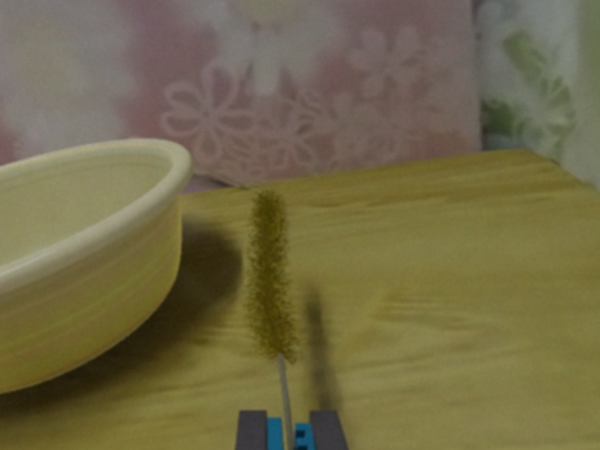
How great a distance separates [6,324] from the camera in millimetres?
159

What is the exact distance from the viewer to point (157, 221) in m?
0.210

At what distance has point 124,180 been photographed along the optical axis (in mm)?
321

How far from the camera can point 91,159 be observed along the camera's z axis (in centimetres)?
32.1

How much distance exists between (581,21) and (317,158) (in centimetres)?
21.6

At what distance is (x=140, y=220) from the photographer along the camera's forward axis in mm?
180

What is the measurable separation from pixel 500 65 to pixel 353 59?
0.129 metres

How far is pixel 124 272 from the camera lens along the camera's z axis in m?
0.193

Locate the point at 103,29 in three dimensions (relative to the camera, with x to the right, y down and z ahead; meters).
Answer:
(-0.187, -0.182, 0.366)

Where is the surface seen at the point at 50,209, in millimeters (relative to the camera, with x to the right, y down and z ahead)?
(-216, -13, 323)

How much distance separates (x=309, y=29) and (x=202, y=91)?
111 millimetres

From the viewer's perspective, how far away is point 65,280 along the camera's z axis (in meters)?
0.167

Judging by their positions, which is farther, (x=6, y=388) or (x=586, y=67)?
(x=586, y=67)

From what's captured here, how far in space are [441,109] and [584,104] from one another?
0.107m

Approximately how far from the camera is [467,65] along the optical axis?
38.4 cm

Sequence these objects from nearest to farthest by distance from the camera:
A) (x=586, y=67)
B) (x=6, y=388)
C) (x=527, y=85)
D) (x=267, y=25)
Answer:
(x=6, y=388) < (x=586, y=67) < (x=267, y=25) < (x=527, y=85)

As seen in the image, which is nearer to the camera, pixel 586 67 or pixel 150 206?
pixel 150 206
